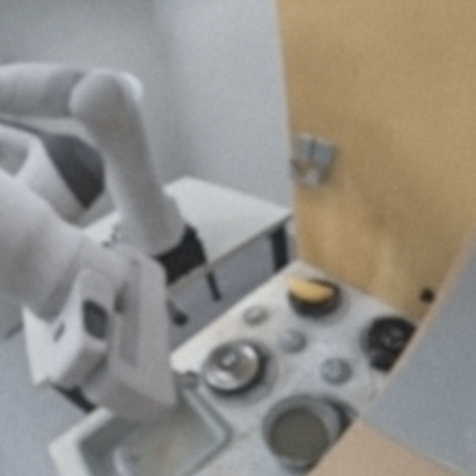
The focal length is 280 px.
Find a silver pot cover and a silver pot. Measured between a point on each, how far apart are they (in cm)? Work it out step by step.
Silver pot cover: at (232, 360), depth ≈ 40.6 cm
Silver pot: at (307, 443), depth ≈ 31.0 cm
Gap in the image plane ≈ 13.3 cm
Depth gap = 40.6 − 31.0 = 9.6 cm
Total distance = √(gap in the image plane² + depth gap²) = √(13.3² + 9.6²) = 16.4 cm
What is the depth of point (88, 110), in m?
0.310
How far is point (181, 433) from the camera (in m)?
0.414
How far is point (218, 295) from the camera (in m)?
1.556
